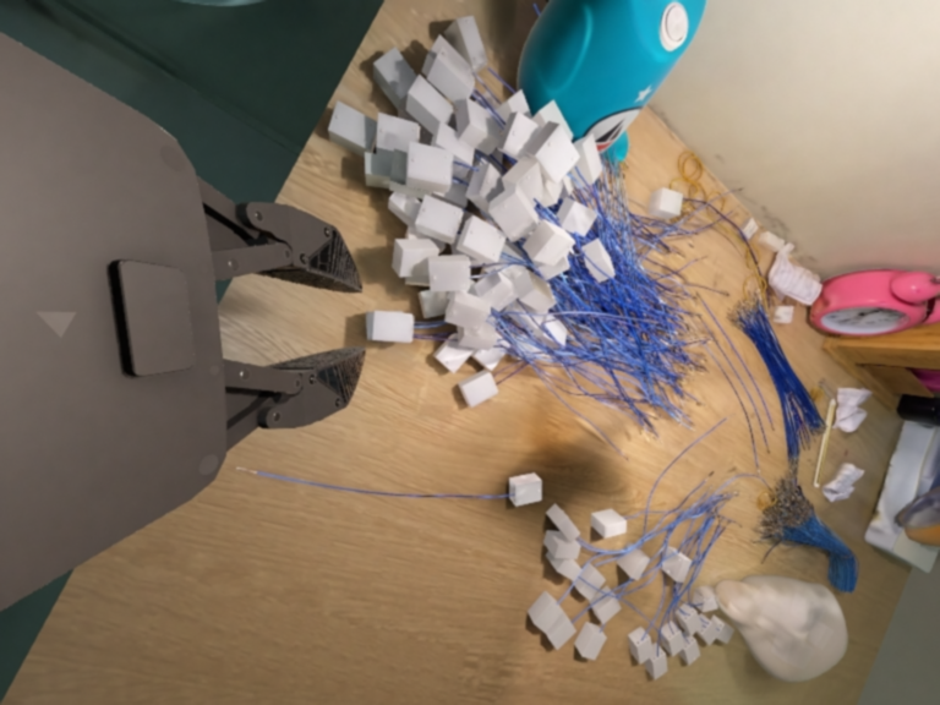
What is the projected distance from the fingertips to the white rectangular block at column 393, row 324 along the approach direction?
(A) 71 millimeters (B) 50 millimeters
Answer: B
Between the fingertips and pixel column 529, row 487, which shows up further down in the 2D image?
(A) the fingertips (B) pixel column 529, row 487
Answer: B
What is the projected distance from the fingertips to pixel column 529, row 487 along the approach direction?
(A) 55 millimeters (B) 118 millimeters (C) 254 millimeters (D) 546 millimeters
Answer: B
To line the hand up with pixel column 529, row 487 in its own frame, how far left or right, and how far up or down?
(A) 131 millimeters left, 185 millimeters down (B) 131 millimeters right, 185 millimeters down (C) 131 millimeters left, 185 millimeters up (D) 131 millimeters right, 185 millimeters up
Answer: B
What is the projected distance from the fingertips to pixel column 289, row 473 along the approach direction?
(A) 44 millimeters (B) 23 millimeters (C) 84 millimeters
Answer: A
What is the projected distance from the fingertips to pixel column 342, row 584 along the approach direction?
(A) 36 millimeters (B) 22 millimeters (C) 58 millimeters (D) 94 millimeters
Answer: C
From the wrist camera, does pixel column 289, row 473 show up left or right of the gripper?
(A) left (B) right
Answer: A
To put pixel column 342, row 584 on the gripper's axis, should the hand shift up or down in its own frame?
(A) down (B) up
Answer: A
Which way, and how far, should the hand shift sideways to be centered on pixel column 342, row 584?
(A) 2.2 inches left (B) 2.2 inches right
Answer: A
